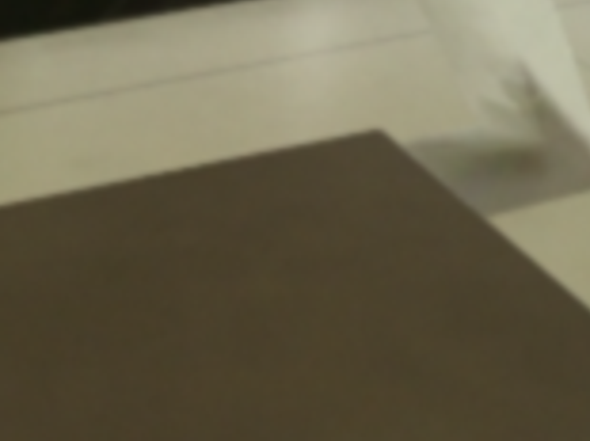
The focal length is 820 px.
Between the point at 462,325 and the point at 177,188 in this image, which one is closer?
the point at 462,325

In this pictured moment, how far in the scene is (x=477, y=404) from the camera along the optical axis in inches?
6.59

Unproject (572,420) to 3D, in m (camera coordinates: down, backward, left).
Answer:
(0.040, -0.166, -0.055)

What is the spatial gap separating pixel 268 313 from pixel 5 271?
0.213 ft

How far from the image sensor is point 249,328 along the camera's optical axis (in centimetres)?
18.1

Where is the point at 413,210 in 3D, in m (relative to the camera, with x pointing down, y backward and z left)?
(-0.002, -0.226, -0.031)

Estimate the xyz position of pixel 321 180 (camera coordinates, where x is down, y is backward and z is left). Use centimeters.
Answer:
(-1.1, -23.6, -0.7)

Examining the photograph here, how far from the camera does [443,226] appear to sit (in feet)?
0.72

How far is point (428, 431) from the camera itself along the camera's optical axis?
160 mm

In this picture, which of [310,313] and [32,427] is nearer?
[32,427]

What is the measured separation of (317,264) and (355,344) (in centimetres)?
2.9

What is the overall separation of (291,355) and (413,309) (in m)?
0.03

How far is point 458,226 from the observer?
22.1 centimetres

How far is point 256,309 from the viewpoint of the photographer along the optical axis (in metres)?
0.19

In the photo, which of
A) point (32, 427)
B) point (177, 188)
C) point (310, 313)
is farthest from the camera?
point (177, 188)

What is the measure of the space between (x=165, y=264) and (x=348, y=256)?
45mm

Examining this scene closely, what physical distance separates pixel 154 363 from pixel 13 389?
0.03 meters

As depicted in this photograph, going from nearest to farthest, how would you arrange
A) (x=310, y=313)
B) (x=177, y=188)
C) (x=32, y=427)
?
(x=32, y=427)
(x=310, y=313)
(x=177, y=188)

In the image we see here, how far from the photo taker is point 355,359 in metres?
0.18

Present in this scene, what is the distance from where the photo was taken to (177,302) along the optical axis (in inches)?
7.37

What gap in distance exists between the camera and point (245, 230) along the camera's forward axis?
0.700ft

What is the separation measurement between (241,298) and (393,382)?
4.1 centimetres
